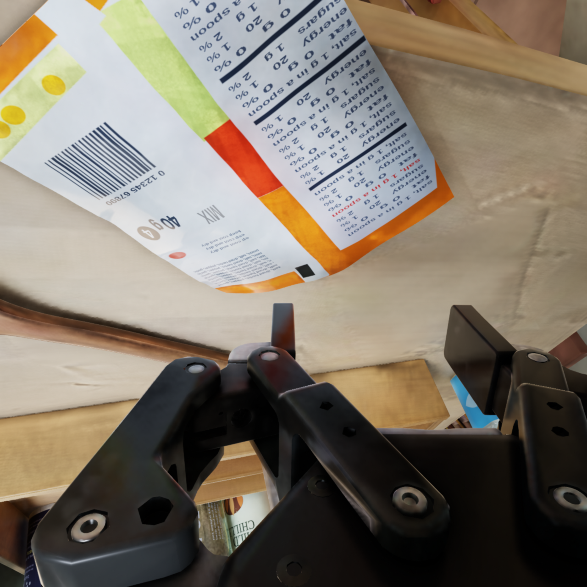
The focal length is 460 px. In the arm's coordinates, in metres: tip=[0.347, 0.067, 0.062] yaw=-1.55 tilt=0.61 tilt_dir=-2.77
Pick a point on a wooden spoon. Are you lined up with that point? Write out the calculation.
Wooden spoon: pixel (141, 346)
Spot straight below the gripper: (339, 254)
Error right in the picture ≈ -0.099 m
Error up in the picture ≈ -0.082 m
Picture right, in the arm's axes = (cos(yaw), sin(yaw)) = (cos(-1.55), sin(-1.55)) = (0.021, -1.000)
Picture up, in the arm's axes = (-sin(yaw), cos(yaw)) = (1.000, 0.021)
Move = error right × picture right + error up × picture up = -0.099 × (0.021, -1.000) + (-0.082) × (1.000, 0.021) = (-0.084, 0.097) m
Target = tip + move = (0.347, 0.067) + (-0.084, 0.097) = (0.263, 0.164) m
Length of the move = √((-0.084)² + 0.097²) = 0.128 m
Lined up (within 0.02 m)? 0.128 ≥ 0.02, so no
